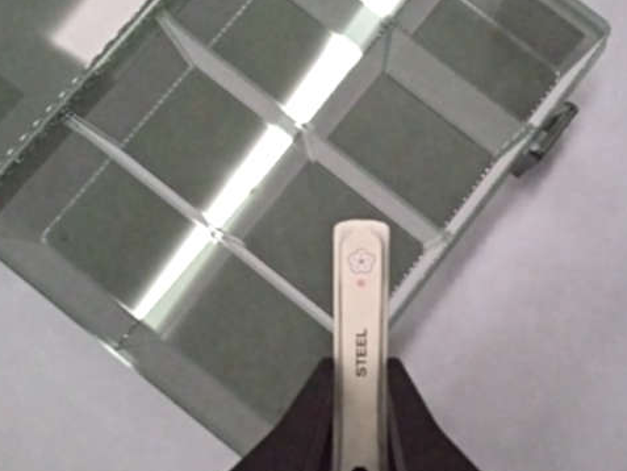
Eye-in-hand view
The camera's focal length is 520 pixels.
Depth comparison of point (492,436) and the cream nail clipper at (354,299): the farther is point (492,436).
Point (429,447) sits 8 centimetres from the camera.
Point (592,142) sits 21 centimetres from the camera.
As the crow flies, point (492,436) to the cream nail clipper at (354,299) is 12 centimetres.
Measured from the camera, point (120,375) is 22 centimetres away.
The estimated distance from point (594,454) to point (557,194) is 11 centimetres.
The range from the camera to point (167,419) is 21 centimetres.
